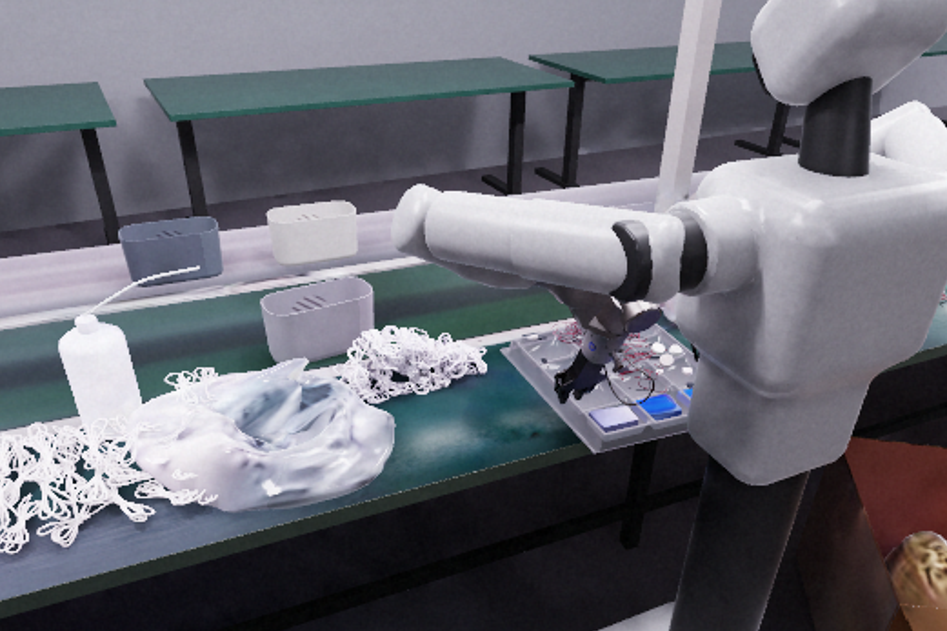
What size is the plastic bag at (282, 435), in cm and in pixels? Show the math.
Physical size ≈ 36.5 cm
Endpoints: (141, 467), (387, 412)
Apparent size = √((387 − 141)² + (467 − 412)²) = 252 px
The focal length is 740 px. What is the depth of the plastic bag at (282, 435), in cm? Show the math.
Depth = focal length × physical size ÷ apparent size = 740 × 36.5 ÷ 252 = 107.2 cm
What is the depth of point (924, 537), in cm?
173.4
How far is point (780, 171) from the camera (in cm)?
78.7
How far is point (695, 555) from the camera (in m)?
1.082
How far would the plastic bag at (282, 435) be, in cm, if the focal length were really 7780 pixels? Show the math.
Depth = focal length × physical size ÷ apparent size = 7780 × 36.5 ÷ 252 = 1126.9 cm
